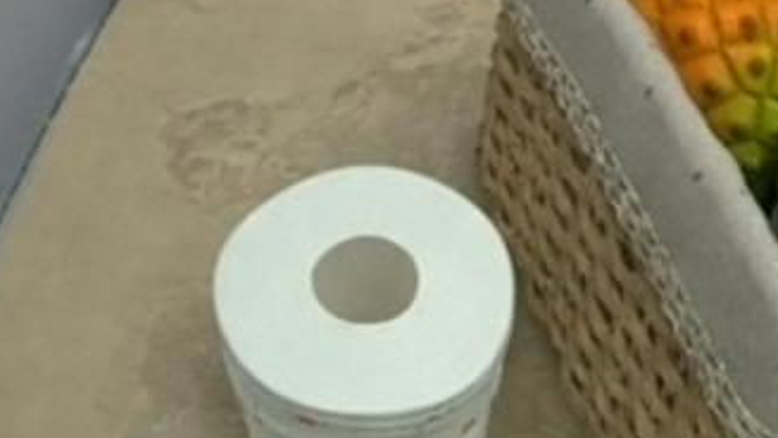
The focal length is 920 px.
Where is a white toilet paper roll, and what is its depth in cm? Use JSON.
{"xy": [353, 305], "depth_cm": 37.5}
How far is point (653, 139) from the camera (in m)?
0.302
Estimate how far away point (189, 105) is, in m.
0.537
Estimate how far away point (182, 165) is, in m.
0.511
